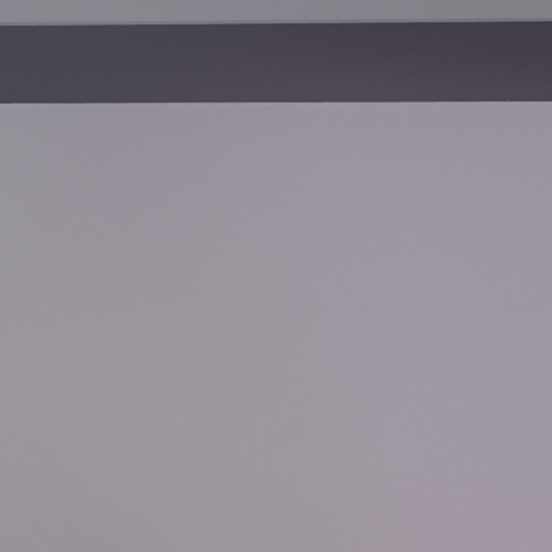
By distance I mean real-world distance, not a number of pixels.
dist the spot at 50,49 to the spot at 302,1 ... 3.1 in
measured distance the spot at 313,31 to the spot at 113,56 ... 2.5 in
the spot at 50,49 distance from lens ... 16.2 in
